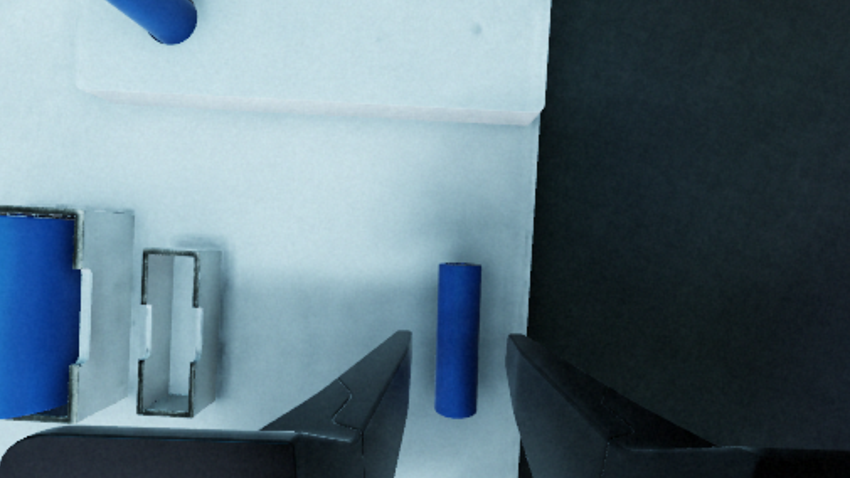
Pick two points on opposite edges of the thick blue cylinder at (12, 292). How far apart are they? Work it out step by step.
True span ~ 5.8 cm
Endpoints: (8, 416), (16, 213)
Span in the image = sqrt((16 - 8)**2 + (416 - 213)**2) = 203 px
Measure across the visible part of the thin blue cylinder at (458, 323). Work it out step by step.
True span ~ 5.0 cm
Endpoints: (455, 418), (460, 262)
Span in the image = sqrt((460 - 455)**2 + (418 - 262)**2) = 156 px
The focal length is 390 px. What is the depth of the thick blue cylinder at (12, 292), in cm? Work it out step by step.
Depth = focal length * true span / span in the image = 390 * 5.8 / 203 = 11.1 cm
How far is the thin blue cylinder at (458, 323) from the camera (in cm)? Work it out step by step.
Depth = focal length * true span / span in the image = 390 * 5.0 / 156 = 12.5 cm
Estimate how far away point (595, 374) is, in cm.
14.3
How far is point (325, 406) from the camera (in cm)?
6.4
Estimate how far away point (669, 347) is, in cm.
14.2
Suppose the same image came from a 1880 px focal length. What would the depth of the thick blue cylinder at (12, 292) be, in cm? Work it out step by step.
Depth = focal length * true span / span in the image = 1880 * 5.8 / 203 = 53.7 cm
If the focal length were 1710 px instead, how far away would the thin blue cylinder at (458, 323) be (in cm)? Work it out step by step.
Depth = focal length * true span / span in the image = 1710 * 5.0 / 156 = 54.8 cm
